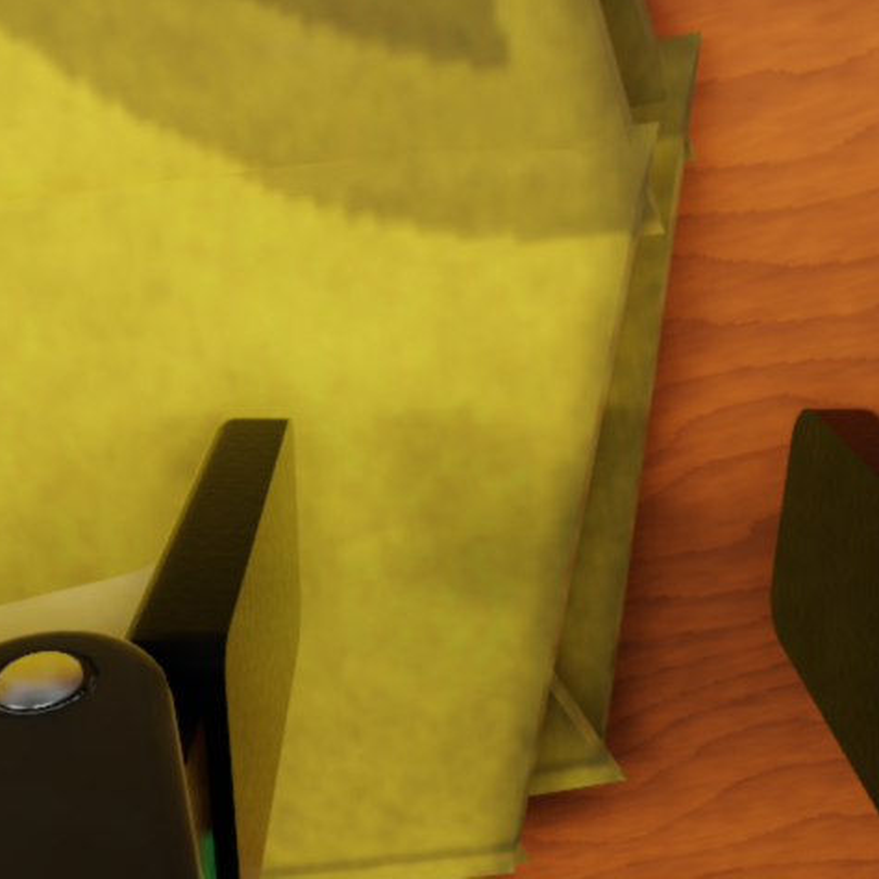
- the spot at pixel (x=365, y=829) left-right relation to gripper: Left
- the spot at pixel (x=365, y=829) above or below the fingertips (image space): Below
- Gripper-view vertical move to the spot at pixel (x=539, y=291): Up
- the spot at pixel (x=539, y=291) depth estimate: 4 in
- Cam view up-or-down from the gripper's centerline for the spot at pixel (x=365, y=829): Down
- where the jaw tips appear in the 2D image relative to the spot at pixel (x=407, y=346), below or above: Below
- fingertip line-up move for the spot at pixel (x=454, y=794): Left: 0 in / down: 2 in
